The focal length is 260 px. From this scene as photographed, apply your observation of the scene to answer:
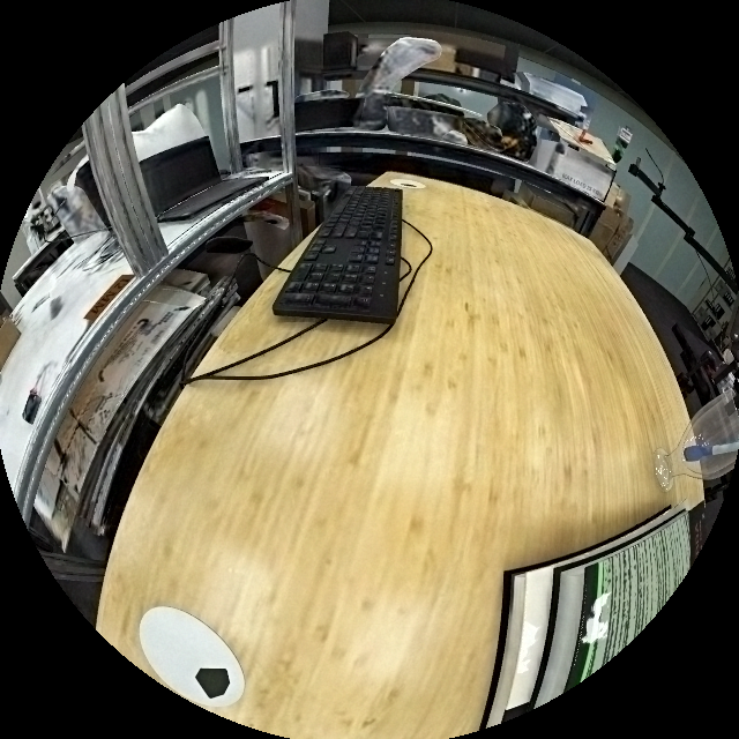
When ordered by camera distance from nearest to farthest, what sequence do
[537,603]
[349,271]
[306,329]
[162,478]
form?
[537,603] < [162,478] < [306,329] < [349,271]

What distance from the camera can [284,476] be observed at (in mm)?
164

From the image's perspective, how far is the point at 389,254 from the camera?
0.950 ft

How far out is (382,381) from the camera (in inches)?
8.43

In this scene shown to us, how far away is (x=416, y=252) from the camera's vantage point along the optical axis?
0.343 m

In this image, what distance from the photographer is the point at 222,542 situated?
0.426 feet

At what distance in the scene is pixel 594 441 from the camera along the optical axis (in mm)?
187

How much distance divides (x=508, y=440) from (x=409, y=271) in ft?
0.736

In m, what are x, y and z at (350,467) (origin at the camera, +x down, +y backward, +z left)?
(0.068, -0.172, 0.013)

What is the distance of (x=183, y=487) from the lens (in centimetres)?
14.7

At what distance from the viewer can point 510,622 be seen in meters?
0.097

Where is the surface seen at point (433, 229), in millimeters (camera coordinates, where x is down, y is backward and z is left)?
(-245, -401, -112)

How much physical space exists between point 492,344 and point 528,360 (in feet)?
0.146

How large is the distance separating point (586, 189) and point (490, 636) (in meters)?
1.420

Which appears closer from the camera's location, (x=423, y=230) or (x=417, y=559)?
(x=417, y=559)

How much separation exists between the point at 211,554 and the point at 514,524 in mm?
217

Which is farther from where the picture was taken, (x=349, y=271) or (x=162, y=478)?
(x=349, y=271)
